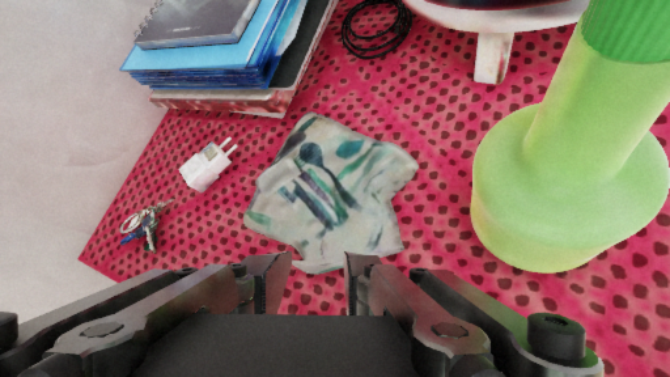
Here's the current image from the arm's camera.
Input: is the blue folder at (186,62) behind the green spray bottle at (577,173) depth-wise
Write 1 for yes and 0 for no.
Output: 1
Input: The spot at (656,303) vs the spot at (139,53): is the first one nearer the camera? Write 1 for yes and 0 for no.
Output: 1
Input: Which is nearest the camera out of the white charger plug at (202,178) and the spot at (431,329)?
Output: the spot at (431,329)
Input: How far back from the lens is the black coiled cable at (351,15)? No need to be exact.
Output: 38 centimeters
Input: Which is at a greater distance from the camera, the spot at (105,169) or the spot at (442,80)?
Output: the spot at (105,169)
